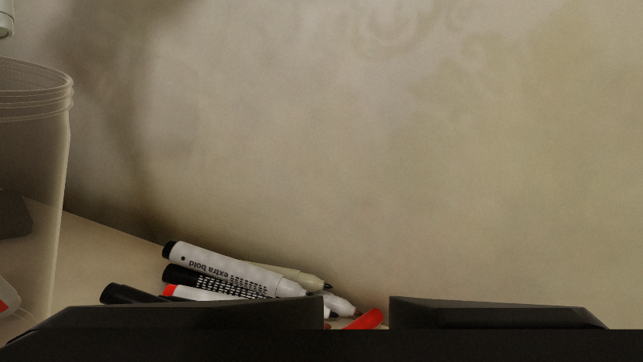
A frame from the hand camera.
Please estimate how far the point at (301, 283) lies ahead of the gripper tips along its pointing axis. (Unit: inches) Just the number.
8.9
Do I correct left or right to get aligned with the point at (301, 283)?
left
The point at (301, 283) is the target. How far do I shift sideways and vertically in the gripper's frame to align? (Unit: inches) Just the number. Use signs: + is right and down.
[-2.3, 3.0]
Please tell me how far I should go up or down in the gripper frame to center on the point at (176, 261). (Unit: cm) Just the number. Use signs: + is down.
5.4
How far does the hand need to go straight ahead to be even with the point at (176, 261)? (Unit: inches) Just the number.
8.6
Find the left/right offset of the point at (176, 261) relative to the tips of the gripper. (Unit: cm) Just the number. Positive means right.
-15.9
